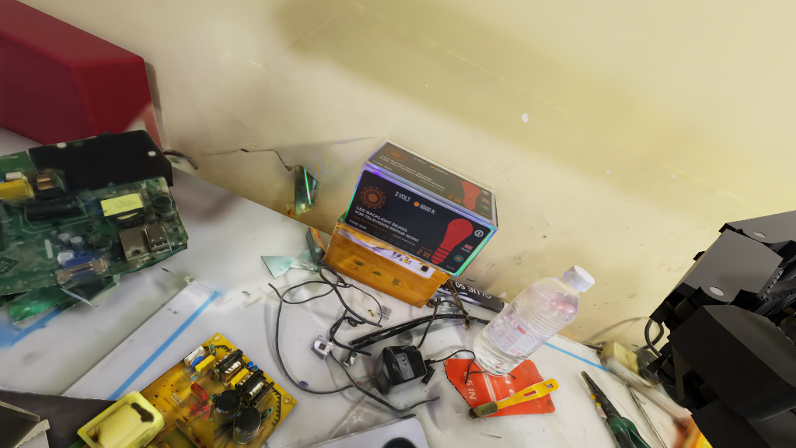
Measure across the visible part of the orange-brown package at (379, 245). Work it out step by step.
Actual span ≈ 17.7 cm
Edges: (337, 219), (442, 283)
Apparent span = √((442 − 337)² + (283 − 219)²) = 123 px
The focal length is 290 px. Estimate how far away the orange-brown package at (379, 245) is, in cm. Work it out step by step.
Distance = focal length × actual span ÷ apparent span = 290 × 17.7 ÷ 123 = 41.7 cm
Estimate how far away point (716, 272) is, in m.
0.113
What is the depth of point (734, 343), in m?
0.094
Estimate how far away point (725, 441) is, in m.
0.108
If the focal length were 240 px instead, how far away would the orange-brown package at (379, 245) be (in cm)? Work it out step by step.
Distance = focal length × actual span ÷ apparent span = 240 × 17.7 ÷ 123 = 34.5 cm
